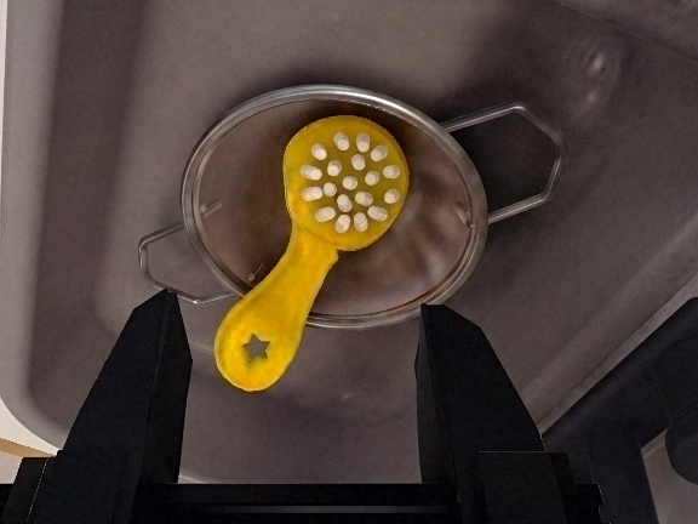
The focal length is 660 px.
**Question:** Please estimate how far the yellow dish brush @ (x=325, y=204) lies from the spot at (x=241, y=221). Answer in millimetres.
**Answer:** 41 mm.

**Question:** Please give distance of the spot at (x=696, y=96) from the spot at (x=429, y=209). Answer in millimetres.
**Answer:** 92 mm.

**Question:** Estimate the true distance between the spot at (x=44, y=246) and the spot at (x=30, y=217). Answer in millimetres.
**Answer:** 16 mm.

